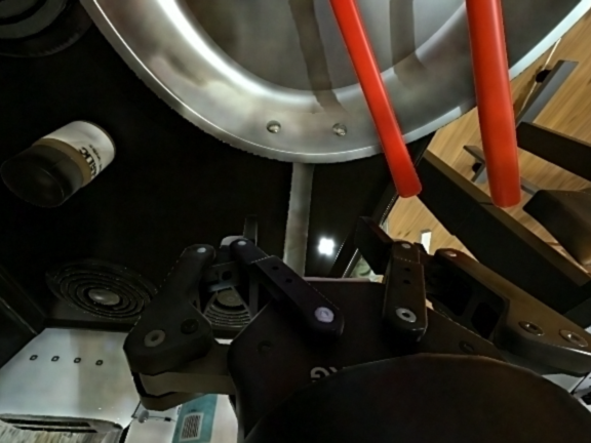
Query: Say how far the red utensil at [496, 55] is from the stove coil at [115, 289].
Result: 49.7 centimetres
Query: How far from the camera would you say the red utensil at [496, 55] is?
Result: 16.0 centimetres
Query: What's the z-distance of the spot at pixel [53, 23] from the camera?
Result: 15.9 centimetres
